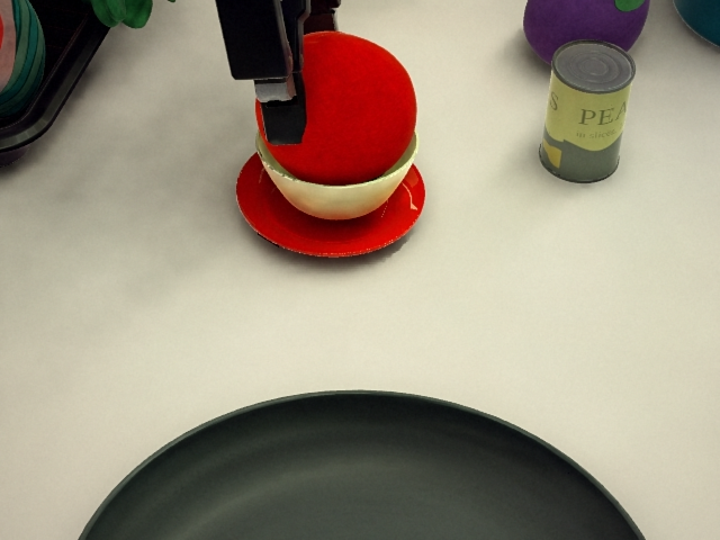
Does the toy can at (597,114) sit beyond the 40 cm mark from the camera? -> yes
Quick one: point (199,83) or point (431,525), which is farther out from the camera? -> point (199,83)
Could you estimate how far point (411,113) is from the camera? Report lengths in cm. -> 91.0 cm
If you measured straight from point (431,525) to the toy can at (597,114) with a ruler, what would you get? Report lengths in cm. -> 25.5 cm
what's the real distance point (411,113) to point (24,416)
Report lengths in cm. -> 23.7 cm
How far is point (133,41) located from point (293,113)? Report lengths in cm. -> 20.5 cm
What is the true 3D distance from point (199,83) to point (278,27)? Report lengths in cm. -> 20.2 cm
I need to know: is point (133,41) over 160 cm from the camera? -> no
